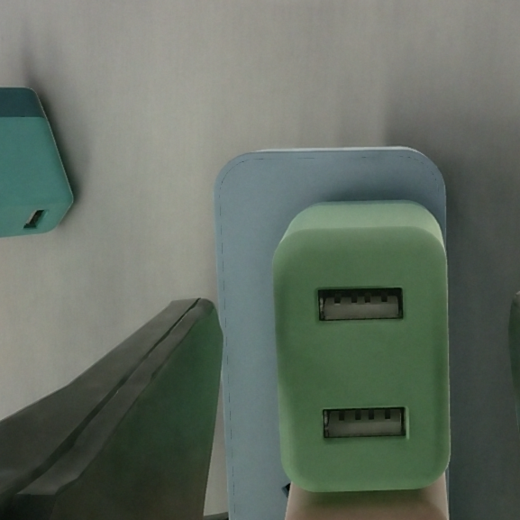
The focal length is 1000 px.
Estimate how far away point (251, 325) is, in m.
0.193
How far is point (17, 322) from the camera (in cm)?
39.0
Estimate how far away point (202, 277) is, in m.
0.290
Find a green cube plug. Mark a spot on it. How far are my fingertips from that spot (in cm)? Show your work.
Where the fingertips would meet: pixel (360, 288), depth ≈ 14.3 cm
Green cube plug: pixel (327, 267), depth ≈ 14.5 cm
Forward = object depth − fingertip depth = 14.5 − 14.3 = 0.2 cm
Right of the fingertips ≈ -0.5 cm
Down from the fingertips ≈ -0.3 cm
Total distance = √(forward² + right² + down²) = √(0.2² + (-0.5)² + (-0.3)²) = 0.6 cm
